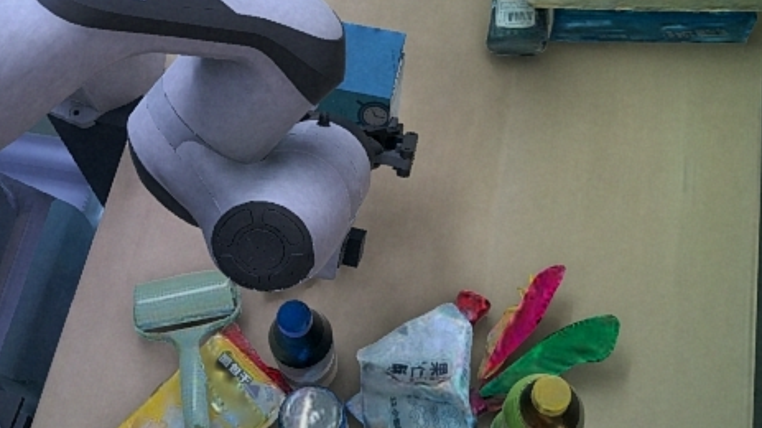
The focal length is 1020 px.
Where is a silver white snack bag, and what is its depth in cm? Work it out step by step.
Position in the image: (415, 369)
Opposite edges: (360, 381), (468, 372)
Apparent size = sqrt((468 - 360)**2 + (381 - 372)**2) = 108 px
Physical size ~ 10.5 cm
Depth = focal length * physical size / apparent size = 1020 * 10.5 / 108 = 99.2 cm
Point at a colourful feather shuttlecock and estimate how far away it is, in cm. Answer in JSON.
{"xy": [590, 341], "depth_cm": 98.1}
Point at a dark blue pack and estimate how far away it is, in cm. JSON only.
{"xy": [701, 25], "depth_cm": 114.0}
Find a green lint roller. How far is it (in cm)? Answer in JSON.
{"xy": [201, 295], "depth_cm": 105.3}
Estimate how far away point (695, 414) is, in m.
0.982
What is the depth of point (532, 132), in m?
1.145
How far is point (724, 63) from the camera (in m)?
1.154
